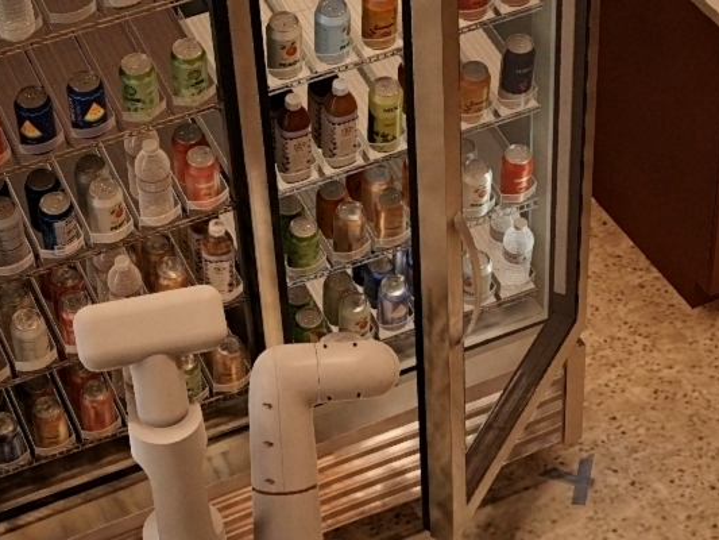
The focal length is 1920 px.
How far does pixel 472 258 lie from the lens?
10.604ft

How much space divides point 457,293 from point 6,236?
817 mm

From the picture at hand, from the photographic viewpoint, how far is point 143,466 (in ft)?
9.760

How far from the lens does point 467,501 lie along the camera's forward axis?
3741mm

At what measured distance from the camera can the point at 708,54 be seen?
14.339ft

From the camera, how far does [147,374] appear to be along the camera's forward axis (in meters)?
2.925

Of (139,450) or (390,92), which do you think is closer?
(139,450)

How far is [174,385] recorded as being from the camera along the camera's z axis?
2939 millimetres

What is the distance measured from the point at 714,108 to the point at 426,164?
4.951ft

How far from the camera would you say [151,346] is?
114.51 inches

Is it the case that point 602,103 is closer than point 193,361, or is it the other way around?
point 193,361

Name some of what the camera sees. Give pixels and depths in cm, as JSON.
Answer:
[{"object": "blue can", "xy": [11, 440], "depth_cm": 374.2}, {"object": "fridge door", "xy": [484, 186], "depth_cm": 331.6}]

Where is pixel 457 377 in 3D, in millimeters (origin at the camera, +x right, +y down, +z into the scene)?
(178, 194, 3463)

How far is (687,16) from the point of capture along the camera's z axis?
4406mm

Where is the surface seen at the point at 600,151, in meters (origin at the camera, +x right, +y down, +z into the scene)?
(0.639, -0.312, 5.068)

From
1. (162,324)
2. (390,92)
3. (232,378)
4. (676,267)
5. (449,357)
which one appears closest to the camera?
(162,324)

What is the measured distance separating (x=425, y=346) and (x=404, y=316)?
2.083 feet

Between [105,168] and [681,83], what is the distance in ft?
5.255
